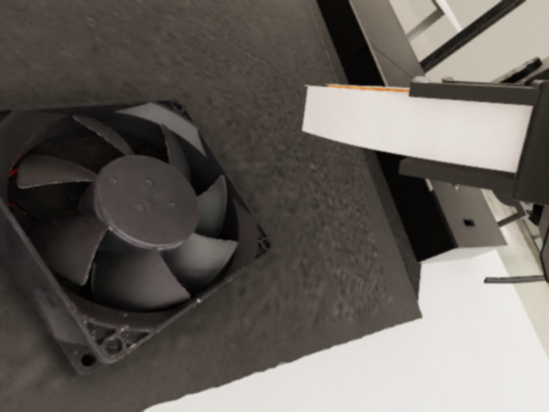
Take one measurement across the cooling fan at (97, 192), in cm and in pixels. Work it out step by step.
True size ≈ 9.3 cm
Endpoints: (39, 105), (180, 316)
Apparent size = √((180 - 39)² + (316 - 105)²) = 254 px
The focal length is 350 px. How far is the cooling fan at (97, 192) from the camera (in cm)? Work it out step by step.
Depth = focal length · true size / apparent size = 350 · 9.3 / 254 = 12.8 cm
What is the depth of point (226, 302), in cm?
17.7
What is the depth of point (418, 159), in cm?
9.3
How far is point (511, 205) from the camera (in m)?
1.744
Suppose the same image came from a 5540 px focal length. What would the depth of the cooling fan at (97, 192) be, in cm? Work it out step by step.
Depth = focal length · true size / apparent size = 5540 · 9.3 / 254 = 202.8 cm
